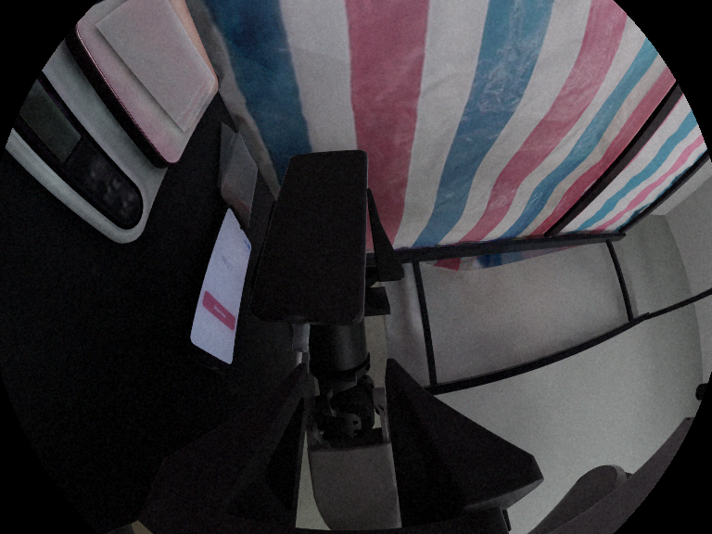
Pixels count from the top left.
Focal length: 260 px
How much more depth does the black phone at (310, 202) have than the plug at (302, 333)?

48 mm

Of the two, pixel (150, 199) and pixel (212, 126), which is closest to the camera?

pixel (150, 199)

Say how far pixel (464, 44) is from the black phone at (310, 202).

217 mm

How far is it from the plug at (302, 333) over to pixel (212, 126)?

242 mm

Tell me how far it is between pixel (150, 199) and pixel (324, 264).

129 mm

At what distance from the camera does pixel (377, 0) appear?

132 mm

